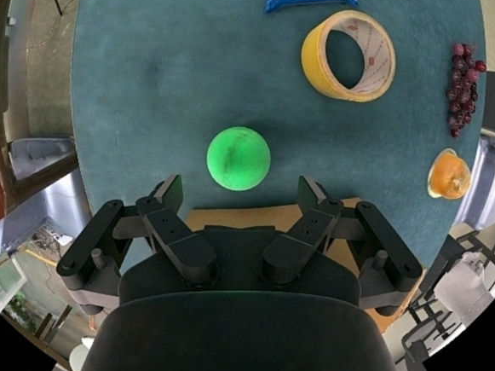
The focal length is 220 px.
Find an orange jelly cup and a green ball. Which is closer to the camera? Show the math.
Orange jelly cup: pixel (456, 171), depth ≈ 21.8 cm
Green ball: pixel (236, 154), depth ≈ 18.6 cm
Compare the depths: 18.6 < 21.8
Closer: green ball
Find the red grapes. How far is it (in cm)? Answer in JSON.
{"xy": [463, 101], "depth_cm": 19.4}
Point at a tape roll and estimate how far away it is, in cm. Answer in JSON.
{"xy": [371, 47], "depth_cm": 19.1}
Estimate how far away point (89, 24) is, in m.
0.192
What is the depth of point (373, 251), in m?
0.077
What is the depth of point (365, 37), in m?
0.189
